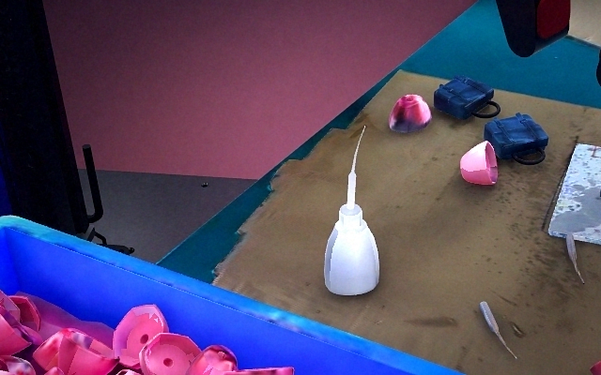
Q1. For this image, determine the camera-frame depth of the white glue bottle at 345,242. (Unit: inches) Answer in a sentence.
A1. The range from the camera to the white glue bottle at 345,242 is 25.9 inches.

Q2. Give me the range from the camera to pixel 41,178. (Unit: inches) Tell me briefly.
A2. Pixel 41,178 sits 41.8 inches from the camera.

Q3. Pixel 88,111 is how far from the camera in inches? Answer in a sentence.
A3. From where the picture was taken, pixel 88,111 is about 90.7 inches away.

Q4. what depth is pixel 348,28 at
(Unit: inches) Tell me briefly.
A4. Measured from the camera, pixel 348,28 is 101.3 inches away.

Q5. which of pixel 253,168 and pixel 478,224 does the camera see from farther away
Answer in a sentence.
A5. Comparing pixel 478,224 and pixel 253,168, the more distant object is pixel 253,168.

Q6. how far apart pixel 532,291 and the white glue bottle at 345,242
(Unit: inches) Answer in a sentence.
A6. In the real scene, pixel 532,291 and the white glue bottle at 345,242 are separated by 5.2 inches, point to point.

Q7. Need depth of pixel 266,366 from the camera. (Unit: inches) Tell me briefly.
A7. From the lens, pixel 266,366 is about 22.9 inches away.

